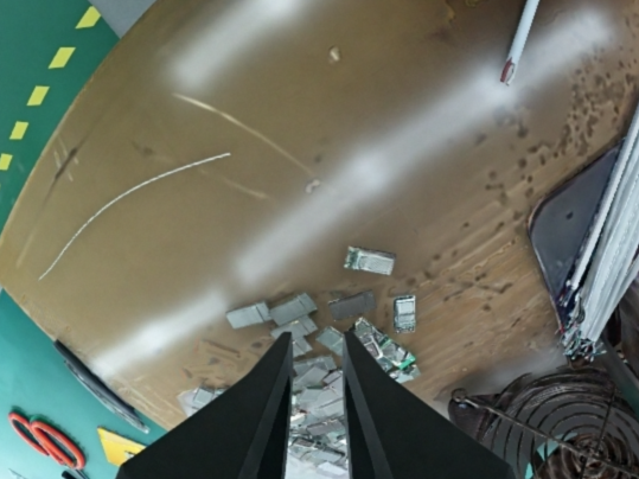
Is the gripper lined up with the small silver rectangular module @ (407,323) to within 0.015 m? No.
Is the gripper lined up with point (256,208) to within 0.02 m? No.
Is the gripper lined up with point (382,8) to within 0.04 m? No.
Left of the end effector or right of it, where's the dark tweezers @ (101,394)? left
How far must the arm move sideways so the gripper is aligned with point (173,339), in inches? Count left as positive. 2.4
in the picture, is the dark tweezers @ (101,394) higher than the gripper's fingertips No.
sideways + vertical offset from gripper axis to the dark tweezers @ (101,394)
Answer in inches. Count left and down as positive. [4.8, 2.7]
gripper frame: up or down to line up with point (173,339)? down
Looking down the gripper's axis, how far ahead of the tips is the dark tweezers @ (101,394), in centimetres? 1.9
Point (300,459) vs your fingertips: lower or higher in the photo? Lower.
